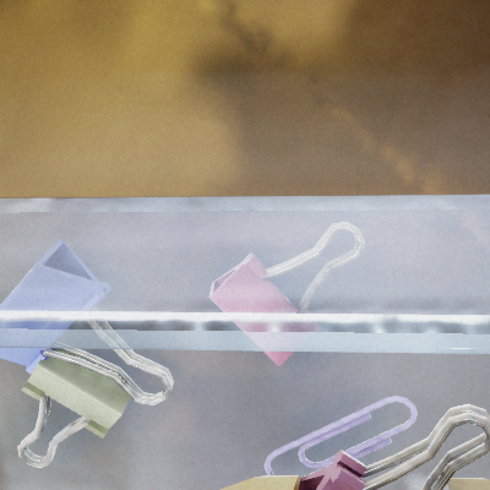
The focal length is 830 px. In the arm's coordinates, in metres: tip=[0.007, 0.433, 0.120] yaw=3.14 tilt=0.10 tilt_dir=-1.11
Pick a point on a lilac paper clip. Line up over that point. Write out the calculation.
Lilac paper clip: at (353, 452)
Spot straight below the gripper: (378, 343)
Offset right in the picture: about -0.004 m
Offset up in the picture: about -0.019 m
Picture right, in the arm's axes = (cos(yaw), sin(yaw)) = (cos(3.14), sin(3.14)) = (-1.000, 0.002)
Picture up, in the arm's axes = (-sin(yaw), cos(yaw)) = (-0.002, -1.000)
Move = offset right * picture right + offset up * picture up = -0.004 * (-1.000, 0.002) + (-0.019) * (-0.002, -1.000) = (0.004, 0.019) m
Goal = tip + move = (0.007, 0.433) + (0.004, 0.019) = (0.011, 0.452) m
Distance to move = sqrt(0.004^2 + 0.019^2) = 0.019 m
Lined up before the move (within 0.02 m)? 0.019 < 0.02, so yes
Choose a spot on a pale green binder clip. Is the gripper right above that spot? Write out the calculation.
Pale green binder clip: at (80, 381)
Spot straight below the gripper: (378, 343)
Offset right in the picture: about -0.047 m
Offset up in the picture: about -0.004 m
Picture right, in the arm's axes = (cos(yaw), sin(yaw)) = (cos(3.14), sin(3.14)) = (-1.000, 0.002)
Picture up, in the arm's axes = (-sin(yaw), cos(yaw)) = (-0.002, -1.000)
Move = offset right * picture right + offset up * picture up = -0.047 * (-1.000, 0.002) + (-0.004) * (-0.002, -1.000) = (0.047, 0.004) m
Goal = tip + move = (0.007, 0.433) + (0.047, 0.004) = (0.054, 0.437) m
Distance to move = sqrt(0.047^2 + 0.004^2) = 0.047 m
Lined up (within 0.02 m)? 0.047 >= 0.02, so no
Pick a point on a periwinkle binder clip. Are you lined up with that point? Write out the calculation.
Periwinkle binder clip: at (27, 353)
Spot straight below the gripper: (378, 343)
Offset right in the picture: about -0.054 m
Offset up in the picture: about 0.001 m
Picture right, in the arm's axes = (cos(yaw), sin(yaw)) = (cos(3.14), sin(3.14)) = (-1.000, 0.002)
Picture up, in the arm's axes = (-sin(yaw), cos(yaw)) = (-0.002, -1.000)
Move = offset right * picture right + offset up * picture up = -0.054 * (-1.000, 0.002) + 0.001 * (-0.002, -1.000) = (0.054, -0.001) m
Goal = tip + move = (0.007, 0.433) + (0.054, -0.001) = (0.061, 0.432) m
Distance to move = sqrt(0.054^2 + (-0.001)^2) = 0.054 m
Lined up (within 0.02 m)? 0.054 >= 0.02, so no
